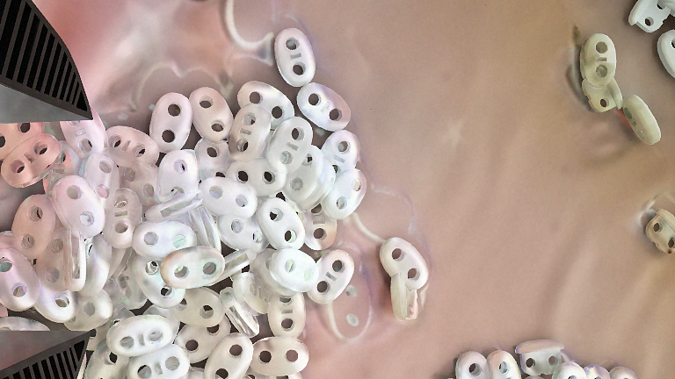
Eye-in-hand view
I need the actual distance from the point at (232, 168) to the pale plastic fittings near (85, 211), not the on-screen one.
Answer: Approx. 0.055 metres
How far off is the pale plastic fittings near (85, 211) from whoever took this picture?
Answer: Approx. 0.263 metres
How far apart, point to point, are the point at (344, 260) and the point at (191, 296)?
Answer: Approx. 0.061 metres
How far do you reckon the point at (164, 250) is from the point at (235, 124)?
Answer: Approx. 0.055 metres
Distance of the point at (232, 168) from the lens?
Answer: Approx. 0.283 metres
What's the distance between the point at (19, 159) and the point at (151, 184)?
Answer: Approx. 0.048 metres
